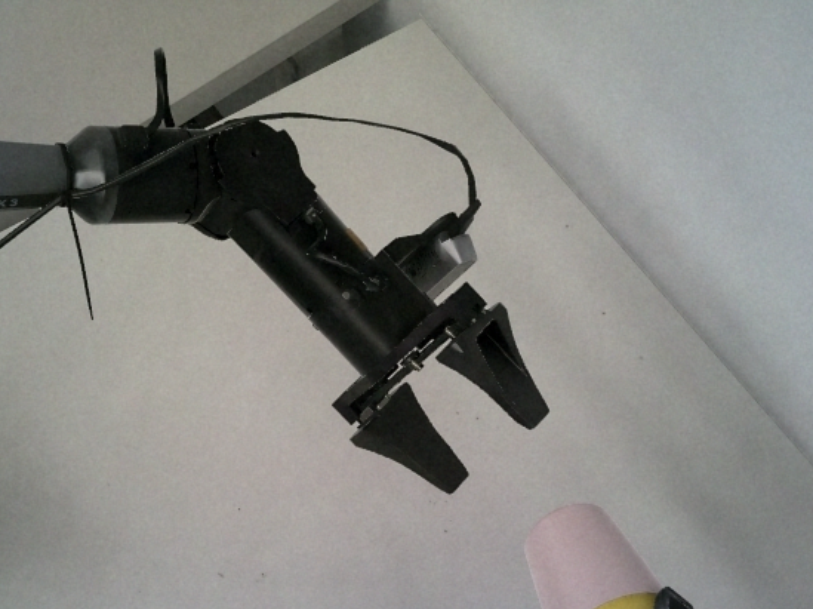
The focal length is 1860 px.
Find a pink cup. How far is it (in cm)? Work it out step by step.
Pixel: (587, 568)
Edge pixels: (534, 586), (629, 540)
Size in pixels = √((629 - 534)² + (586 - 540)²) = 106 px
Physical size ≈ 6.2 cm
Distance = focal length · physical size / size in pixels = 1860 · 6.2 / 106 = 108.8 cm
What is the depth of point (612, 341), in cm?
143.6
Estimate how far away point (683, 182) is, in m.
1.33
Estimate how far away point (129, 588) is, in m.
1.33
